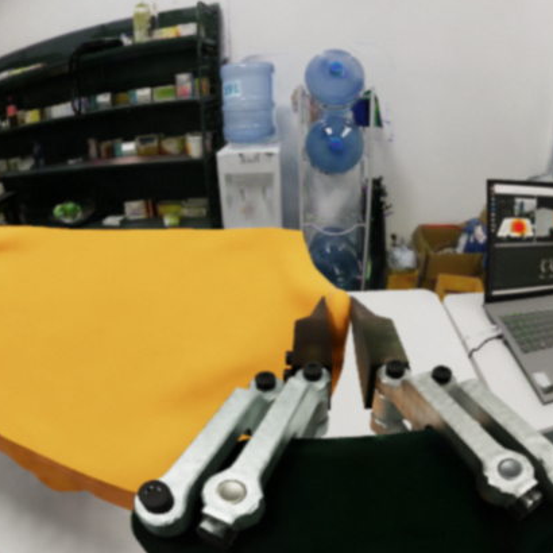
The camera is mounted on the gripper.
Query: If I'm looking through this camera, how far away is the grey laptop @ <545, 290>, in mm?
Result: 575mm.
Query: Compute the norm of the vector from the water jug @ <337, 86> to the grey laptop @ <545, 290>. Use mm.
Result: 1143mm.
Query: I want to know how far the water jug @ <337, 86> is from the camera. Use mm.
Result: 1288mm.
Query: does pixel <258, 517> exceed 87mm in distance from the camera
Result: No.
Query: Pixel <466, 362> — depth, in mm?
Result: 497mm.
